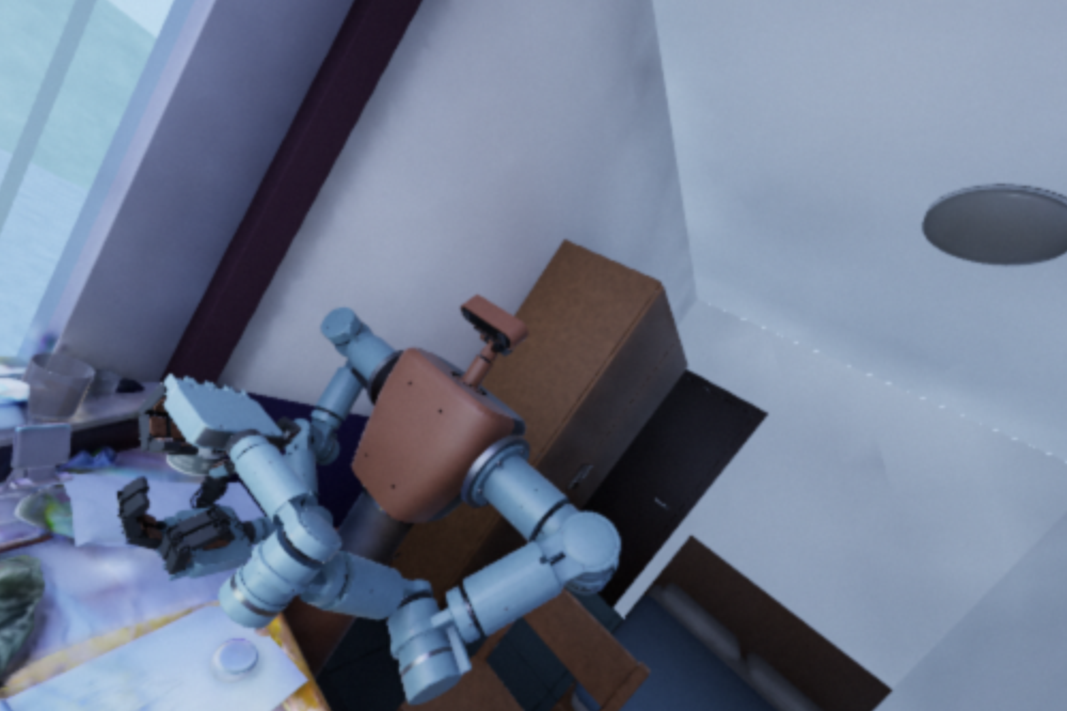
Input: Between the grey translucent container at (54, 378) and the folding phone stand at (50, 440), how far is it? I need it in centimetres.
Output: 13.1
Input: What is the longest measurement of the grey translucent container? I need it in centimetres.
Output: 12.1
